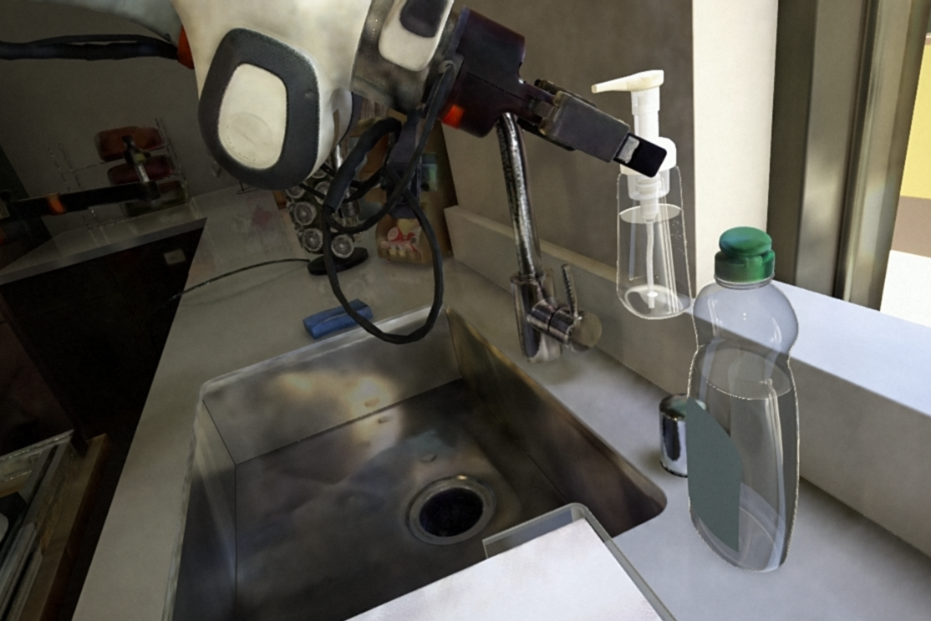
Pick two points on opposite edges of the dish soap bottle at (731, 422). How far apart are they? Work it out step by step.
Real size ≈ 7.0 cm
Edge pixels: (686, 422), (798, 422)
Size in pixels = 798 - 686 = 112 px
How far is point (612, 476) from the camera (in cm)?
52.3
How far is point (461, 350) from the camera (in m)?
0.919
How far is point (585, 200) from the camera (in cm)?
62.4
